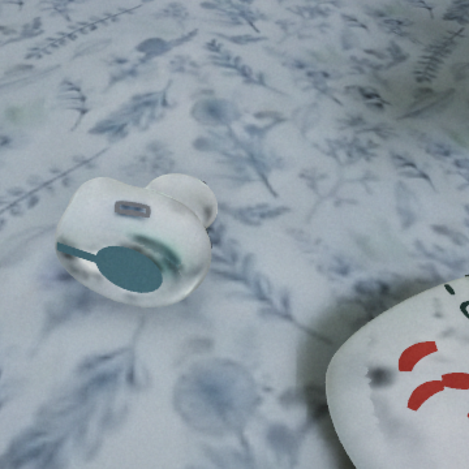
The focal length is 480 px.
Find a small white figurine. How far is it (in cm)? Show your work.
Pixel: (151, 266)
Edge pixels: (54, 240), (209, 240)
Apparent span = 209 − 54 = 155 px
Physical span ≈ 5.6 cm
Distance from the camera = focal length × physical span ÷ apparent span = 480 × 5.6 ÷ 155 = 17.3 cm
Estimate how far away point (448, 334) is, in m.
0.133
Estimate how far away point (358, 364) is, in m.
0.139
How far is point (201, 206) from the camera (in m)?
0.200
